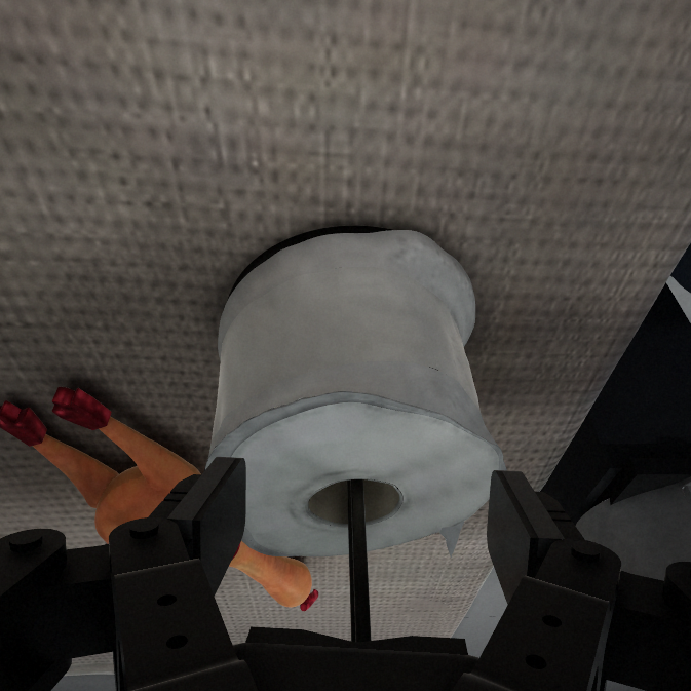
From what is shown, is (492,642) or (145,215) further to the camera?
(145,215)

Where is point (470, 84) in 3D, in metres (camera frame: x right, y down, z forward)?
(0.047, -0.098, 0.217)

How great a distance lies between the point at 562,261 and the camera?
28.4 cm

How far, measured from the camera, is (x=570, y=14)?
0.656 ft

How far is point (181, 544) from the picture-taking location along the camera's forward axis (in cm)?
10.4

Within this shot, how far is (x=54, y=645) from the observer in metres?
0.10

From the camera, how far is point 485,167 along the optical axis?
244 mm

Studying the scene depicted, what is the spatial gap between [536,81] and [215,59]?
119 mm

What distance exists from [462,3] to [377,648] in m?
0.20

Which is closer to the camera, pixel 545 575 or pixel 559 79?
pixel 545 575

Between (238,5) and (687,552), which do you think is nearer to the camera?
(238,5)

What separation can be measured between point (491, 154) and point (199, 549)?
0.635 feet

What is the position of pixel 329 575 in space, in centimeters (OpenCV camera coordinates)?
(-1.6, 22.8, 57.9)

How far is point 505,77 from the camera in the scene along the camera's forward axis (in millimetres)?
216

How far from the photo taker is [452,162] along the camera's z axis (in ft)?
0.79

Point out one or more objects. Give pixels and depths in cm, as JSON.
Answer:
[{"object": "orange rubber chicken", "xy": [147, 478], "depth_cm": 37.9}, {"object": "black paper towel holder", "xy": [356, 530], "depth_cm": 21.8}]

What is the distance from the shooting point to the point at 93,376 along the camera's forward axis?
33.8 cm

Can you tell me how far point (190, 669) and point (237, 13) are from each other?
199mm
